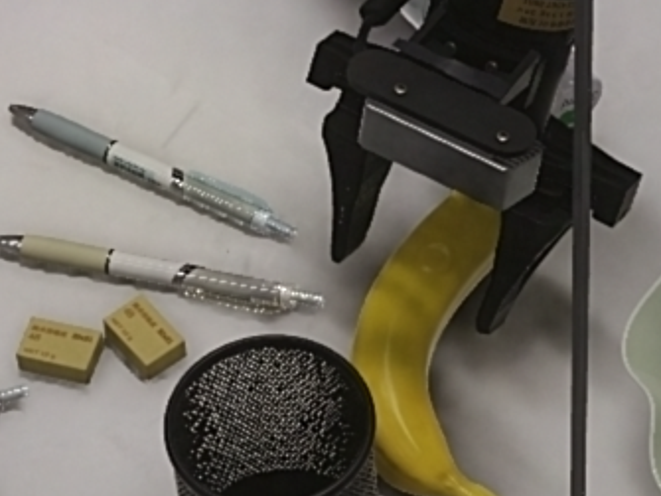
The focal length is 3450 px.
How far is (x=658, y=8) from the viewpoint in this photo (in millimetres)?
1590

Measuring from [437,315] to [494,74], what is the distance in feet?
0.43

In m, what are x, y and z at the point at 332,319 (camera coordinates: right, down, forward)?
(0.001, 0.031, 1.496)

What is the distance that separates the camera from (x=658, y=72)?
1.57 meters

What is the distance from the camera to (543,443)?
145.2 cm

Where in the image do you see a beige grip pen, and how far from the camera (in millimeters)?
[164,269], 1502 millimeters

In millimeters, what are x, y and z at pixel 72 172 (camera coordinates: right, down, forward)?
(-116, -34, 1551)

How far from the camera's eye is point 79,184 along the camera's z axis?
5.073 feet

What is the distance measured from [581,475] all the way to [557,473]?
53.5cm

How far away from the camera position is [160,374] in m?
1.48

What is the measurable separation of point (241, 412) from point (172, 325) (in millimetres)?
56

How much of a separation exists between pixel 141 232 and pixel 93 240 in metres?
0.02

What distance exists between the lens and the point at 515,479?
4.732ft

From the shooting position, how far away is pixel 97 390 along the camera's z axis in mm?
1480

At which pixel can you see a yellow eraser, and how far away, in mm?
[137, 325], 1483 mm

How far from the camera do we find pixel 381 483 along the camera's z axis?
1.44 metres
